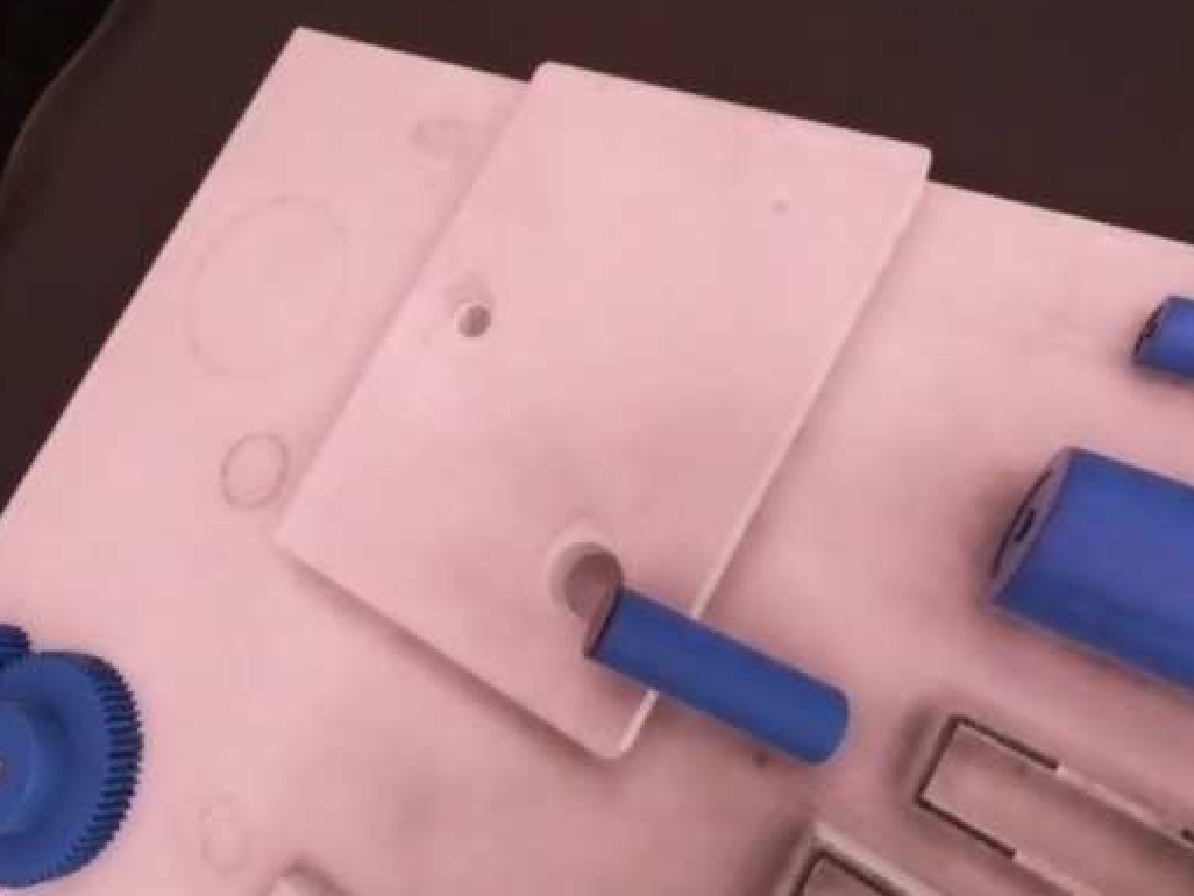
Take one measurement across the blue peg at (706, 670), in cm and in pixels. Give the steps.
Physical size: about 5.2 cm
Endpoints: (593, 616), (844, 736)
Size in pixels = sqrt((844 - 593)^2 + (736 - 616)^2) = 278 px
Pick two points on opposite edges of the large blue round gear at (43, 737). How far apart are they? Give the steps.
Physical size: about 6.1 cm
Endpoints: (43, 652), (43, 881)
Size in pixels = 881 - 652 = 229 px
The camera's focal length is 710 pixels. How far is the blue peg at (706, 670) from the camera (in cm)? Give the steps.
Distance from the camera = focal length * physical size / size in pixels = 710 * 5.2 / 278 = 13.3 cm
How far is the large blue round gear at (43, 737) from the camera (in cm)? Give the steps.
Distance from the camera = focal length * physical size / size in pixels = 710 * 6.1 / 229 = 18.9 cm
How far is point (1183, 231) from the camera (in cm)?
15.5
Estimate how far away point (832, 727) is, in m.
0.134
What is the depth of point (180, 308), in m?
0.237
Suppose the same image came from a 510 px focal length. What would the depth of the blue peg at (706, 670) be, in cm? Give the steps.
Distance from the camera = focal length * physical size / size in pixels = 510 * 5.2 / 278 = 9.5 cm
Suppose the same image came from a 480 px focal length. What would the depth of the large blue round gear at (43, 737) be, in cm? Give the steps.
Distance from the camera = focal length * physical size / size in pixels = 480 * 6.1 / 229 = 12.8 cm
